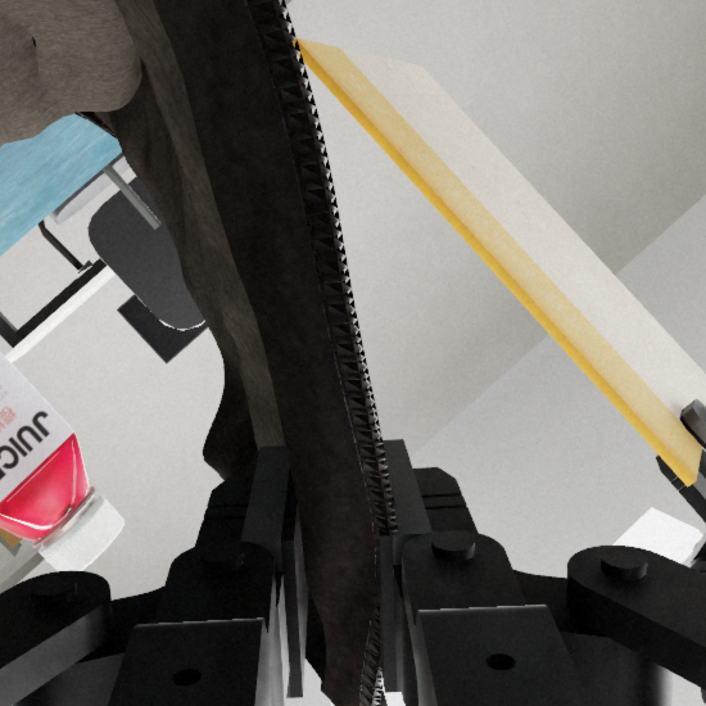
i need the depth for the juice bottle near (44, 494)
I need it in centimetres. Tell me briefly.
Somewhere near 46.3 cm.
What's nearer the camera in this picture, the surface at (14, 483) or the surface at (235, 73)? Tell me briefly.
The surface at (235, 73) is closer.
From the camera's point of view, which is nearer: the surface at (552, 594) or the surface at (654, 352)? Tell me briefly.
The nearer one is the surface at (552, 594).
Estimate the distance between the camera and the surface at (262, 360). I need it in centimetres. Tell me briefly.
16.5 cm from the camera.
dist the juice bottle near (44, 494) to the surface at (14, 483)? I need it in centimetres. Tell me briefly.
Approximately 1.6 cm.
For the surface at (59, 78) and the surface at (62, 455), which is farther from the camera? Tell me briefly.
The farther one is the surface at (62, 455).
